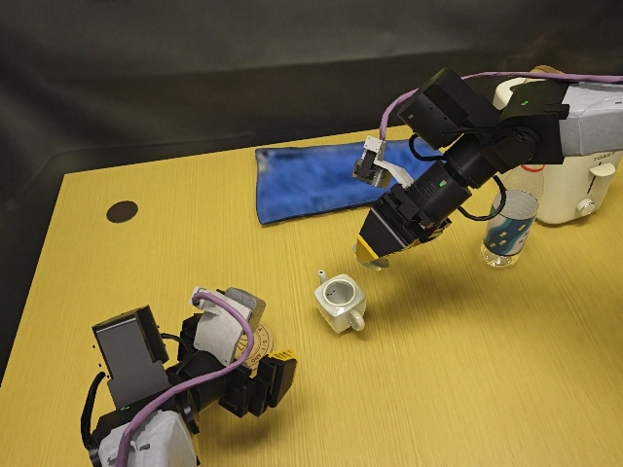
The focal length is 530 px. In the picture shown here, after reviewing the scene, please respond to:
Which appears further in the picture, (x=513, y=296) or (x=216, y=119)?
(x=216, y=119)

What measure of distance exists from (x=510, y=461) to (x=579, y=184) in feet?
1.435

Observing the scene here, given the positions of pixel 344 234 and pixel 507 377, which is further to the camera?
pixel 344 234

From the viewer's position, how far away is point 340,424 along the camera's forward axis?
0.698 meters

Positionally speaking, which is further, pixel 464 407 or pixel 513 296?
pixel 513 296

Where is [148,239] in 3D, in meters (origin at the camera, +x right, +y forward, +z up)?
(-0.294, 0.951, -0.011)

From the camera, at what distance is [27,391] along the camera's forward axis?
2.502 ft

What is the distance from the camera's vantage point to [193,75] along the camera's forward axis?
0.991 m

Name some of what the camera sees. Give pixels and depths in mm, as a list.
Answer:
- white square teapot (342, 301): 818 mm

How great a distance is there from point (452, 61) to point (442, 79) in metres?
0.489

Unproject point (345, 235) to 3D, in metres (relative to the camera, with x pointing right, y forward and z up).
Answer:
(0.059, 0.924, -0.004)

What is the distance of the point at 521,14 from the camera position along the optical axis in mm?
904

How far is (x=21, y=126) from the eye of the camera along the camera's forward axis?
43.22 inches

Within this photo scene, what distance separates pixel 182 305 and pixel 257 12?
1.676 ft

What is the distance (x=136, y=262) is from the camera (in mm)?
917

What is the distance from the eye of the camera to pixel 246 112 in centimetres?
111.8

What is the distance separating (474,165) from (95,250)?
68.1 cm

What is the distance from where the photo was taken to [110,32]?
0.920m
